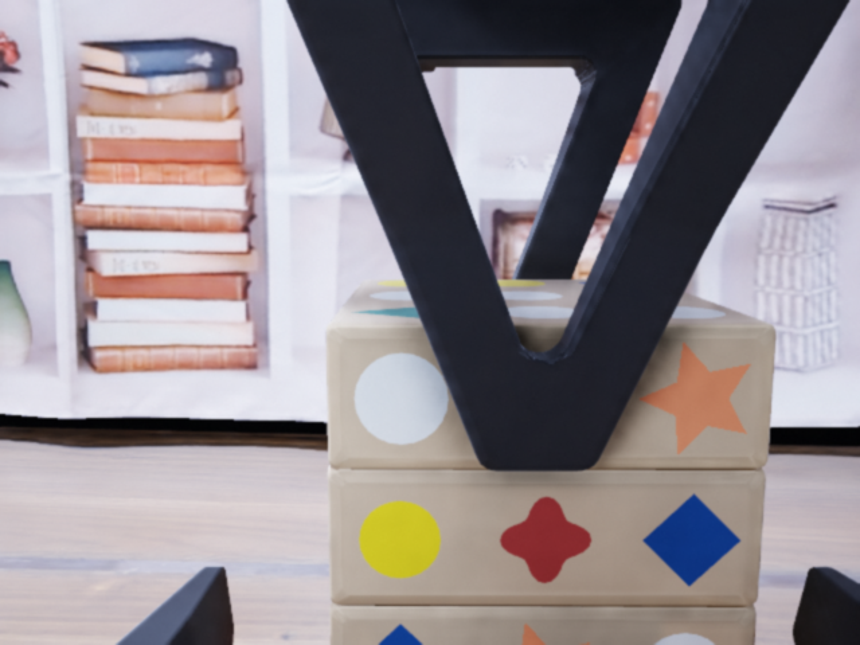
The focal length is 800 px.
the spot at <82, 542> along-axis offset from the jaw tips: 11.3 inches
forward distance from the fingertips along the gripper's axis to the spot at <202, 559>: 10.4 inches
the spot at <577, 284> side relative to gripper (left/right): Right
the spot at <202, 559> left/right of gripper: Left
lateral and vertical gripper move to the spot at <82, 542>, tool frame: Left 8.7 inches, down 9.5 inches
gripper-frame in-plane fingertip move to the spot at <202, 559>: Left 5.6 inches, down 9.3 inches
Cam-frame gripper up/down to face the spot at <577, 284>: Up
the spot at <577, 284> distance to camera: 5.7 inches
